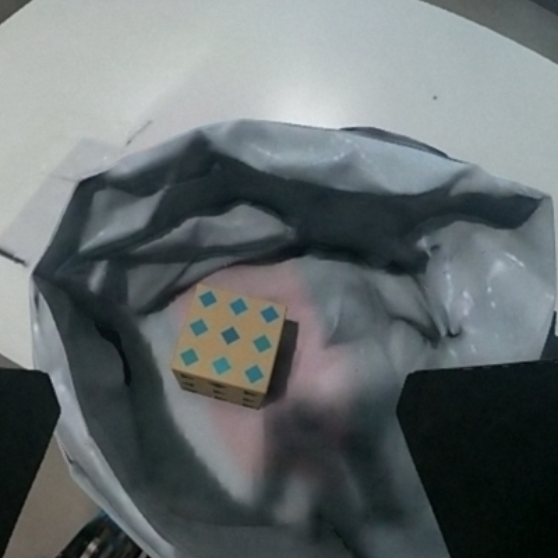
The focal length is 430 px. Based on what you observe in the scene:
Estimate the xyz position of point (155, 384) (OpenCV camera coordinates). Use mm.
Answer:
(-88, 75, 291)

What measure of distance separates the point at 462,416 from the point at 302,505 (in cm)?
23.8

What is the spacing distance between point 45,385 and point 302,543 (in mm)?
226

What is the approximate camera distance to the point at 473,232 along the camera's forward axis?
272mm

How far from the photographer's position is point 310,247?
1.171 feet

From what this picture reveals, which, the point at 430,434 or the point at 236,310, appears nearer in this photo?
the point at 430,434

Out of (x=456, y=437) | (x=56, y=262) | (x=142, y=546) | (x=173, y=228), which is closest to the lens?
(x=456, y=437)

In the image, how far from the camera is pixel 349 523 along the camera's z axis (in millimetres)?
203

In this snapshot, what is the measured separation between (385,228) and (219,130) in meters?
0.13

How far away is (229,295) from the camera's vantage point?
26.4cm

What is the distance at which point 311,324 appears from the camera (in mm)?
308

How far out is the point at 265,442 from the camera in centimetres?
28.1

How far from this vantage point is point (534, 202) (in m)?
0.21

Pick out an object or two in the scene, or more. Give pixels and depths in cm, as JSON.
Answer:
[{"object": "tan patterned cube", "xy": [243, 360], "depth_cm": 24.6}]

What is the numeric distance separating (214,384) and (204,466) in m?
0.07

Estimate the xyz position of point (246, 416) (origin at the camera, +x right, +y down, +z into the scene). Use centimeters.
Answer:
(-2.2, 9.5, 28.7)

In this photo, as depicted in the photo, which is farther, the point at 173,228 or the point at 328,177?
the point at 173,228

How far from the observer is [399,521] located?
0.614 ft
